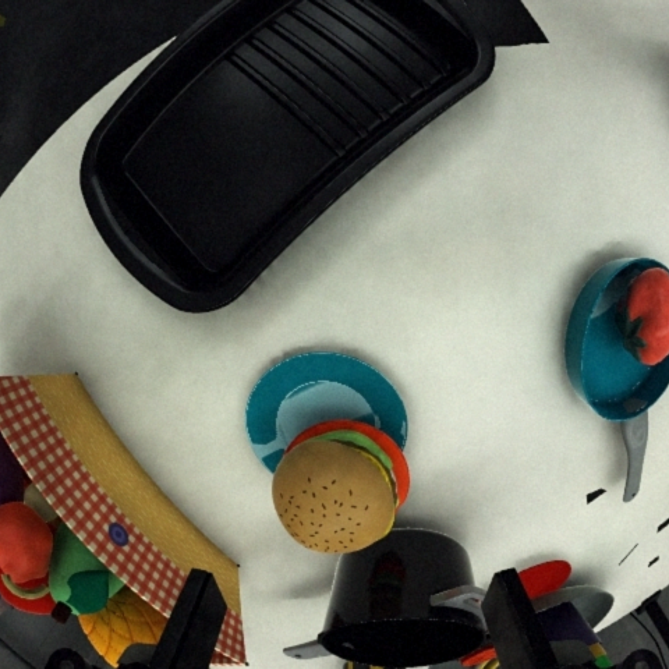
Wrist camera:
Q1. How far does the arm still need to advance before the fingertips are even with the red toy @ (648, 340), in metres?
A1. about 0.072 m

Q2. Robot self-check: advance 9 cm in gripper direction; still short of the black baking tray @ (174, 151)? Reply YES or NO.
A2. YES

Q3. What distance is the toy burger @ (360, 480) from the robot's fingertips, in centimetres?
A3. about 6.2 cm

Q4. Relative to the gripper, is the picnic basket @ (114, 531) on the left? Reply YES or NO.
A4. YES

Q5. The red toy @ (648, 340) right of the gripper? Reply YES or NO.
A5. YES

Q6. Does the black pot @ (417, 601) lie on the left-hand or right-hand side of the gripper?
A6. right

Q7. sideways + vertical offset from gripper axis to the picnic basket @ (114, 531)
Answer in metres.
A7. left by 0.155 m; down by 0.062 m

